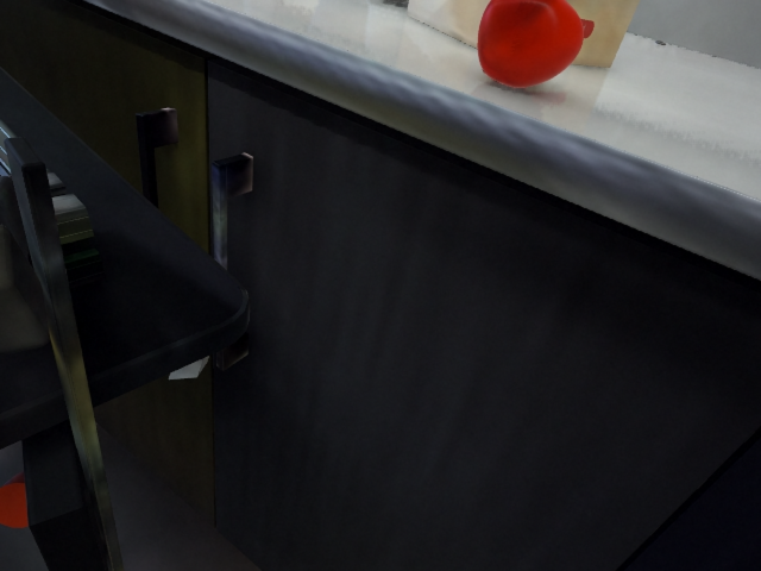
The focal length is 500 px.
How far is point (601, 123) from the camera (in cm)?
27.3
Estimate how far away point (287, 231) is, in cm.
41.3
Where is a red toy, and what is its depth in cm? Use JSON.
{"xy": [516, 39], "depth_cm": 27.0}
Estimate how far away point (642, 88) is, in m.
0.380
